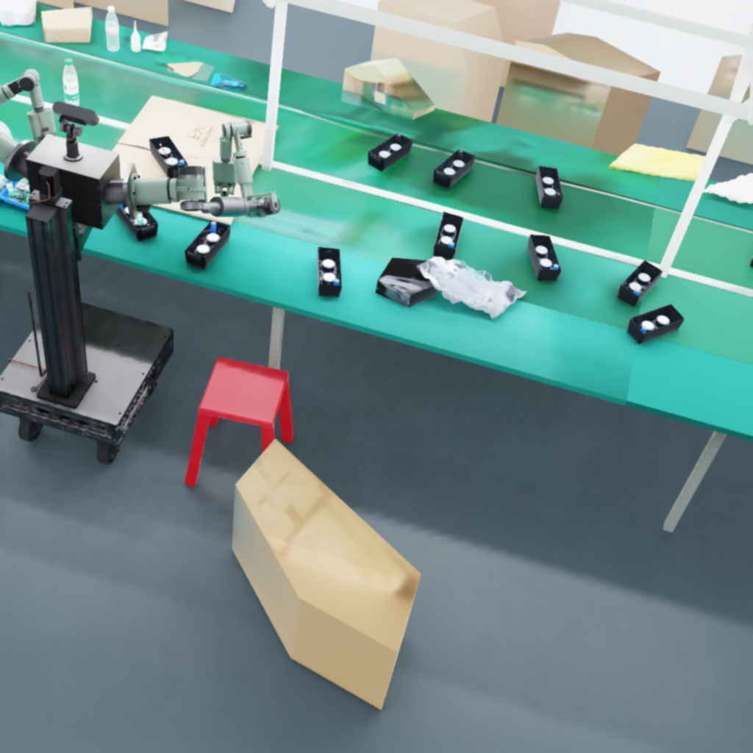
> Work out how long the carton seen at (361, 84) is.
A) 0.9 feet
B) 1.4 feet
B
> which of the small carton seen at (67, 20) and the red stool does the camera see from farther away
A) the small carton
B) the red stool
A
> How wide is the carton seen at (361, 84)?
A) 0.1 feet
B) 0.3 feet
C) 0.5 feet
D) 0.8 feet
D
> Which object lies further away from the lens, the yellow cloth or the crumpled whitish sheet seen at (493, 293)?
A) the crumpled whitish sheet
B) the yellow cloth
B
